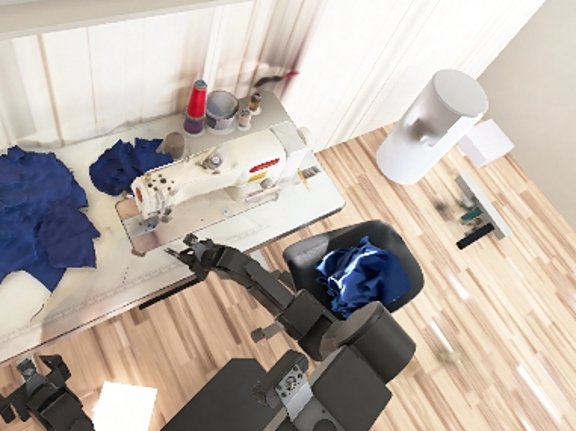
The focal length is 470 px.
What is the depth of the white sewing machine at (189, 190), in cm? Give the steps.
Real size ≈ 59.3 cm
Opposite edges: (121, 219), (305, 143)
Size in pixels = sqrt((305 - 121)^2 + (219 - 143)^2) = 199 px
Distance from the camera = focal length * real size / size in pixels = 470 * 59.3 / 199 = 140.1 cm
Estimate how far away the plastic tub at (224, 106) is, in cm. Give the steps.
Real size ≈ 13.5 cm
Opposite edges: (220, 129), (223, 90)
Size in pixels = sqrt((223 - 220)^2 + (129 - 90)^2) = 39 px
Distance from the camera = focal length * real size / size in pixels = 470 * 13.5 / 39 = 162.7 cm
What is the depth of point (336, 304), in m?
1.694
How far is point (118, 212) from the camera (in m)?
1.391
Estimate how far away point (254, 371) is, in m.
1.767
